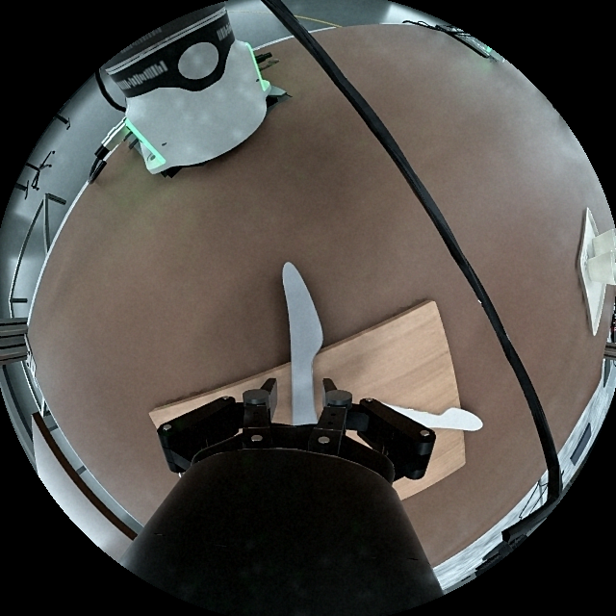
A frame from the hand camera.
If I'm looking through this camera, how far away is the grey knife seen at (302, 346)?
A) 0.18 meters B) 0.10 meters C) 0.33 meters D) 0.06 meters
A)
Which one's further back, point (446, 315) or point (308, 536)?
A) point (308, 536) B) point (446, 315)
B)
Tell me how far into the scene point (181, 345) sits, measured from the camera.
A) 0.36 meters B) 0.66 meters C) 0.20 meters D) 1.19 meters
C)
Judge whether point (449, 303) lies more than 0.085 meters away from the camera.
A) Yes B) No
A)
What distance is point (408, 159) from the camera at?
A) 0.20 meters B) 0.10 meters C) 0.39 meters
A)
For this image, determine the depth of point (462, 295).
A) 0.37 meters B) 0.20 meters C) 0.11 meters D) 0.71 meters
B)
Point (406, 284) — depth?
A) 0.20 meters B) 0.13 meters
A)
